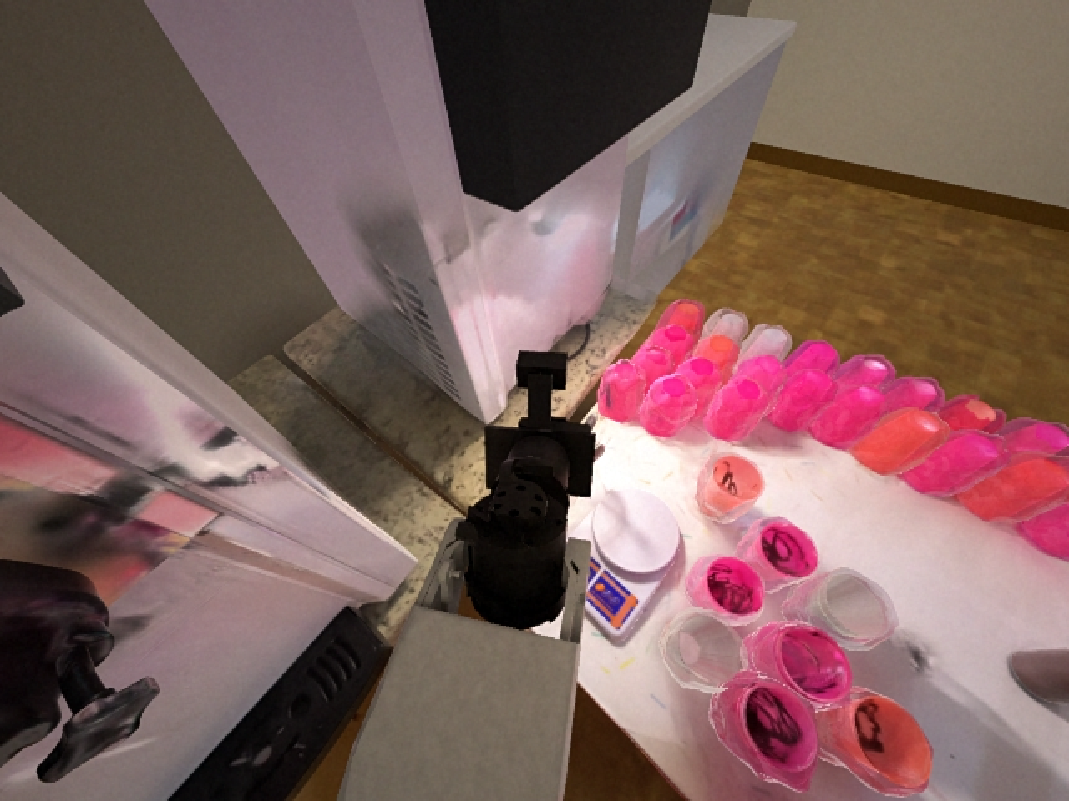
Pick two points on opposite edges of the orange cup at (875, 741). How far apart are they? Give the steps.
Actual size: about 9.1 cm
Endpoints: (855, 775), (899, 704)
Apparent size = sqrt((899 - 855)^2 + (775 - 704)^2) = 84 px
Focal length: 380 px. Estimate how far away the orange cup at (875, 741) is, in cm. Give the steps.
Depth = focal length * actual size / apparent size = 380 * 9.1 / 84 = 41.2 cm
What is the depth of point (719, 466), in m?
0.628
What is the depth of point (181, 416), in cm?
23.6
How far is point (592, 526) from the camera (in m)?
0.654
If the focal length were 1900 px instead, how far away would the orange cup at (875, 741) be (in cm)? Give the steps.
Depth = focal length * actual size / apparent size = 1900 * 9.1 / 84 = 205.8 cm
